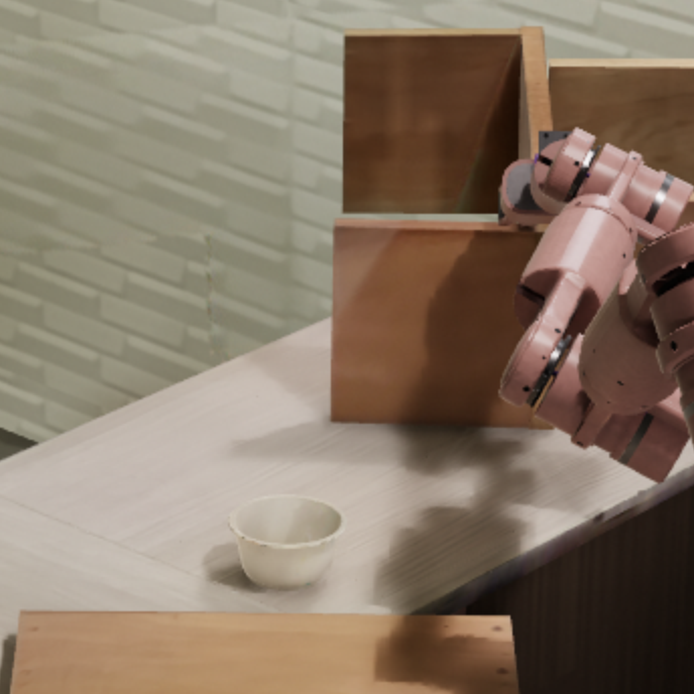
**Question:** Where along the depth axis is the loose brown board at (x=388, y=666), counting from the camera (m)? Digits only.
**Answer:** 3.02

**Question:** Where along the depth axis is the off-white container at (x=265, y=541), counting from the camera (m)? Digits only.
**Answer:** 3.23

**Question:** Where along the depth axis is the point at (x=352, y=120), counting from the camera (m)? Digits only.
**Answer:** 3.87

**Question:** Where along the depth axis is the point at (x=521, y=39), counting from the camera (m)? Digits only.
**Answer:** 3.83

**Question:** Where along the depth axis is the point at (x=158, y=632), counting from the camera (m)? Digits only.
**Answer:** 3.07

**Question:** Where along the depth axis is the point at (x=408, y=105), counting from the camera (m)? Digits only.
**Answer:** 3.86

